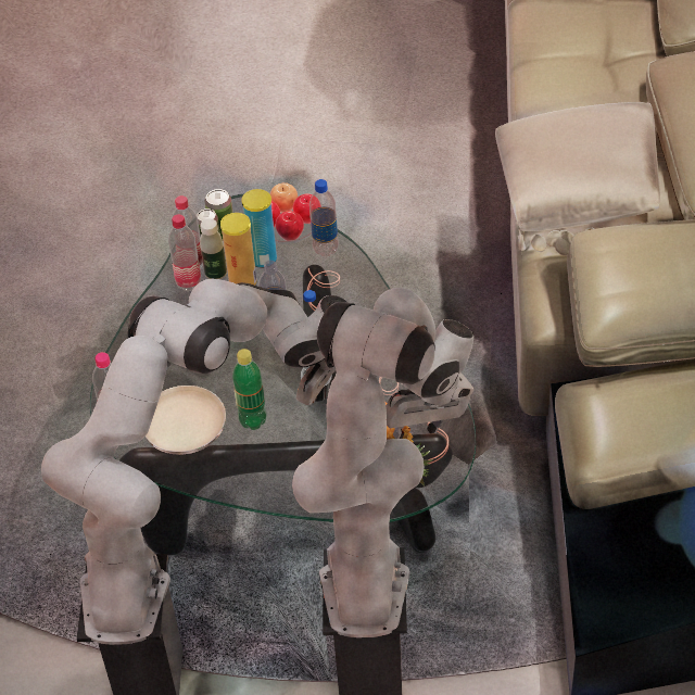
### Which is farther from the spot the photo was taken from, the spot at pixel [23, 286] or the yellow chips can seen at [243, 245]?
spot at pixel [23, 286]

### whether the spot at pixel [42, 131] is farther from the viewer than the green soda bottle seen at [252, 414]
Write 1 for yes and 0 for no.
1

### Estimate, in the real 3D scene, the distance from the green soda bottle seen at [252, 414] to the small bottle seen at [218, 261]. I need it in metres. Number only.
0.50

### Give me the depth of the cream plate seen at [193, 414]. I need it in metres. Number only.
3.66

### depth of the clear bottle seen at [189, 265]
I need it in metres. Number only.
3.86

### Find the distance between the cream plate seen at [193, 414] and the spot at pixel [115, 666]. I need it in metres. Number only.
0.59

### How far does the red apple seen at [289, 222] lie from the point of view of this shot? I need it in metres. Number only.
3.97

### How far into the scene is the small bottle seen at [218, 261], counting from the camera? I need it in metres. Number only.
3.90

